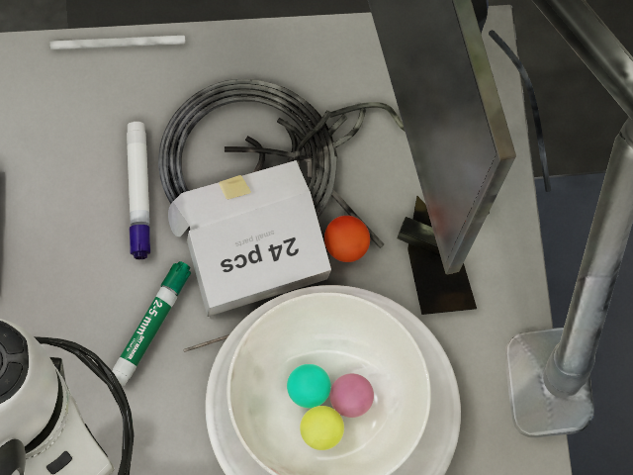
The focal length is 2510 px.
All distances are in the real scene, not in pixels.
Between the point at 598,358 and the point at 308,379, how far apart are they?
1.601 feet

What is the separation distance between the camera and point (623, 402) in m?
2.578

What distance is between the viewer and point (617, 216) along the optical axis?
2.136 metres

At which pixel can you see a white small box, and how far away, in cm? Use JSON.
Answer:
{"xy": [267, 218], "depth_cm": 226.1}

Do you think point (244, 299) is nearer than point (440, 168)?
No

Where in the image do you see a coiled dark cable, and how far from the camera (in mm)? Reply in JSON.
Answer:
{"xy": [220, 94], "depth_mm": 2313}

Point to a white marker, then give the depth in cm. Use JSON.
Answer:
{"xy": [135, 190], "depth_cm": 227.1}

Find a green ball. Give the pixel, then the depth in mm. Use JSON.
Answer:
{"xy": [305, 390], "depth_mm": 2202}

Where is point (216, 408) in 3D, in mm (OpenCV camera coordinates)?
(-89, 151, 2217)

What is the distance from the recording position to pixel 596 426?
2.568 meters

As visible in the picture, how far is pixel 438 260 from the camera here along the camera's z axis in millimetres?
2296

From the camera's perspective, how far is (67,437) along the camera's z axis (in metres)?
1.943

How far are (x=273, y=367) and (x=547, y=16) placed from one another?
41.1cm

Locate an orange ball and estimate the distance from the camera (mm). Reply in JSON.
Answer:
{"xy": [348, 234], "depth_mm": 2270}

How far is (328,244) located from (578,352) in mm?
252

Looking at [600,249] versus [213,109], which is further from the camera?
[213,109]

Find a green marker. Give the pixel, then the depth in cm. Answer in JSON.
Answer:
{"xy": [124, 370], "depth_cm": 222.4}

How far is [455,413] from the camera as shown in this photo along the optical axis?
2.235m

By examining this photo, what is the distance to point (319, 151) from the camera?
2.307 meters

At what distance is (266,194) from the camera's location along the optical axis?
89.34 inches

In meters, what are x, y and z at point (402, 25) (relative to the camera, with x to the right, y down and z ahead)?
(0.070, -0.173, 2.042)

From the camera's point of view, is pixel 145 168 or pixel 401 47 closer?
pixel 401 47

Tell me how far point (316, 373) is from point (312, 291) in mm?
84
